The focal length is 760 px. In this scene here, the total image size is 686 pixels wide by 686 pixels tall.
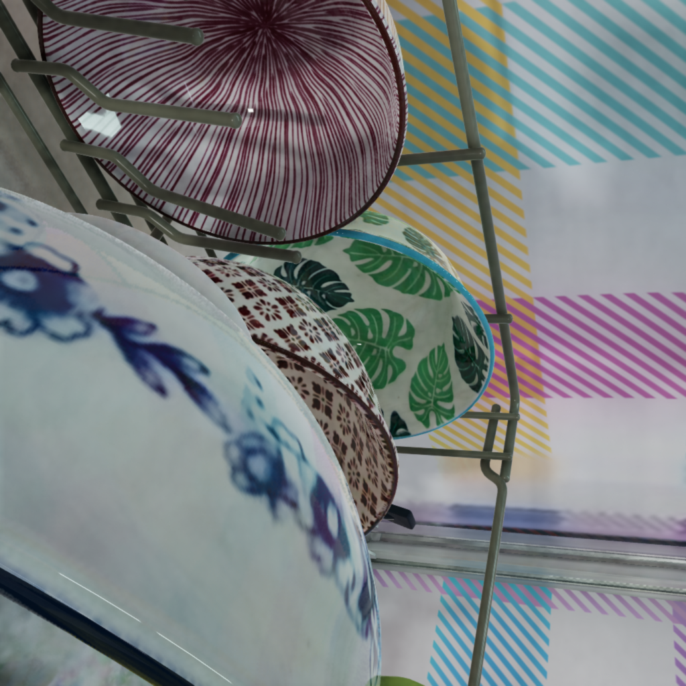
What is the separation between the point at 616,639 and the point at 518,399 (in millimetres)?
291

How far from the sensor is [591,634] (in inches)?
22.59

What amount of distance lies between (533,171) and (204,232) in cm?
20.5

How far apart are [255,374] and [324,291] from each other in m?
0.274

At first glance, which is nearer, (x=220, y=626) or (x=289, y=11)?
(x=220, y=626)

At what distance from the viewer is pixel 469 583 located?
629 mm

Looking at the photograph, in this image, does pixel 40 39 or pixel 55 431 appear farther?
pixel 40 39

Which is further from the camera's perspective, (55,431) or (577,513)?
(577,513)

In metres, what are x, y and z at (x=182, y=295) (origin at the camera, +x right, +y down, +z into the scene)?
(-0.016, -0.005, 0.074)

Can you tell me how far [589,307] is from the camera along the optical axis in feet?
1.477

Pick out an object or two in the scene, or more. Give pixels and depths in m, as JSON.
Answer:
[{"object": "wire dish rack", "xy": [13, 35], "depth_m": 0.227}]

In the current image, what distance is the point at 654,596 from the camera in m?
0.571

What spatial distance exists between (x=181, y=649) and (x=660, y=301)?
0.434 m

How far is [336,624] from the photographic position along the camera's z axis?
0.219ft

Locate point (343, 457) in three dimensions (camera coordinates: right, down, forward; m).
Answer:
(0.000, 0.036, 0.240)

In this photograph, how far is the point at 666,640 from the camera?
1.829 ft

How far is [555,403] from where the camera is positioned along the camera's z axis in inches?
20.12

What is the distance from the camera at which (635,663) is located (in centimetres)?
55.1
